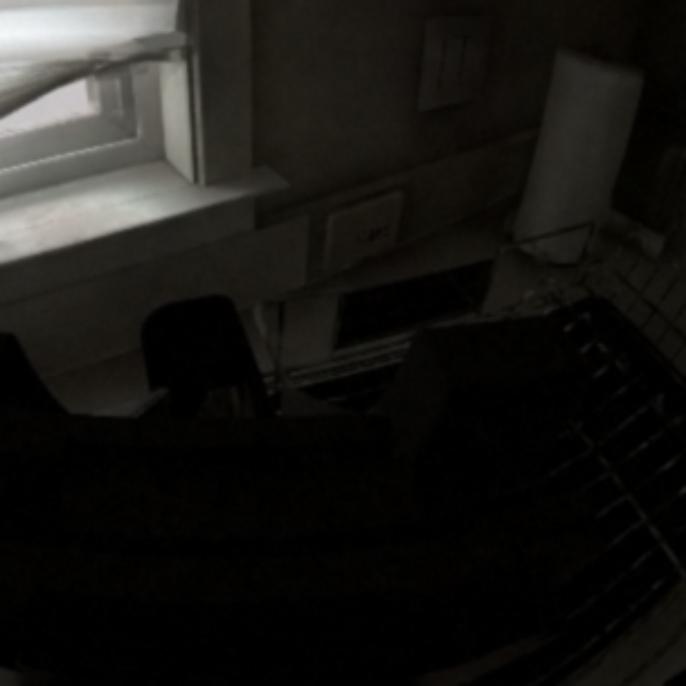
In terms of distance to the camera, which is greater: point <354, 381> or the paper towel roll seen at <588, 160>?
the paper towel roll seen at <588, 160>
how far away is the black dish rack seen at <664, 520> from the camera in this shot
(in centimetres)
about 37.4 centimetres
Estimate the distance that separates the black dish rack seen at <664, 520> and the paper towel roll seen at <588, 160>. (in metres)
about 0.439 metres
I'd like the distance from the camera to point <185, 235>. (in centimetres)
about 45.7 centimetres
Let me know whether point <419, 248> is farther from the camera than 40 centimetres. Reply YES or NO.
YES
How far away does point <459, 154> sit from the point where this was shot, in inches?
about 27.8 inches
